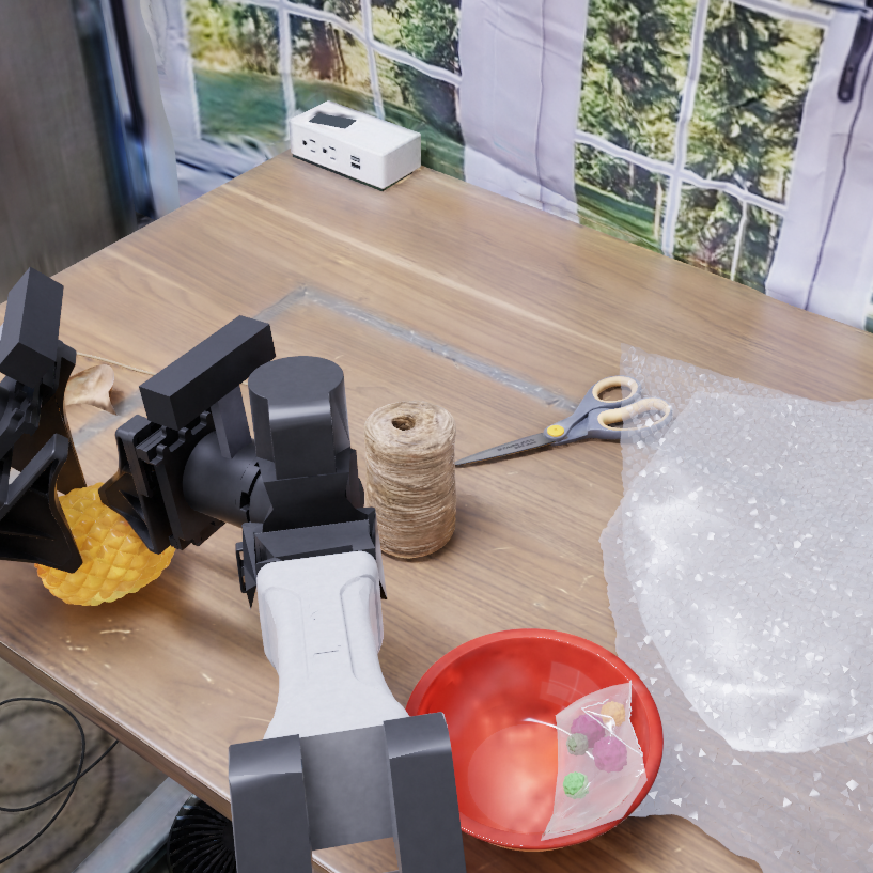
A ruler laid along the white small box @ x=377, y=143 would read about 0.158 m.
